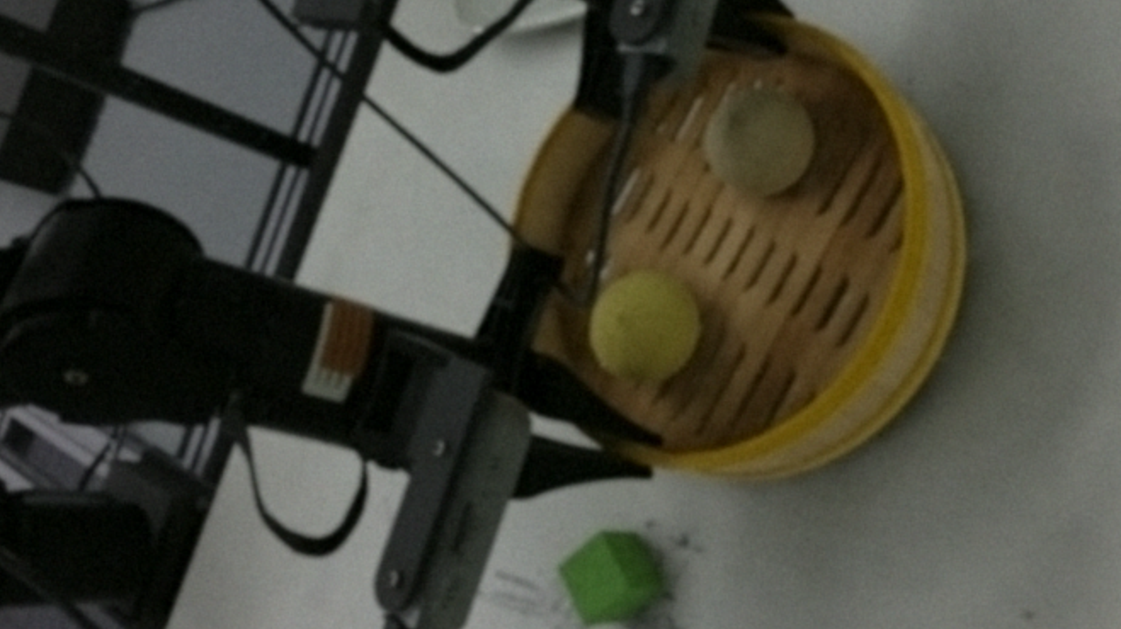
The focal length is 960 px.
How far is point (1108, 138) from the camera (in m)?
0.430
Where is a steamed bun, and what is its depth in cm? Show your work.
Location: (776, 141)
Edge pixels: (705, 141), (813, 141)
Size in the image = 813 - 705 = 108 px
Real size ~ 5.0 cm
Depth = focal length * real size / size in the image = 960 * 5.0 / 108 = 44.4 cm
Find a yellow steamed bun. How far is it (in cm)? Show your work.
Location: (640, 327)
Edge pixels: (644, 272), (644, 382)
Size in the image = 382 - 272 = 110 px
Real size ~ 5.2 cm
Depth = focal length * real size / size in the image = 960 * 5.2 / 110 = 45.4 cm
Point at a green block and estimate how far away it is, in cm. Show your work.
Location: (604, 573)
Edge pixels: (570, 598), (649, 555)
Size in the image = sqrt((649 - 570)**2 + (598 - 555)**2) = 90 px
Real size ~ 4.6 cm
Depth = focal length * real size / size in the image = 960 * 4.6 / 90 = 49.1 cm
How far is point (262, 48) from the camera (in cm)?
88.8
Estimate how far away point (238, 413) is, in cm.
32.7
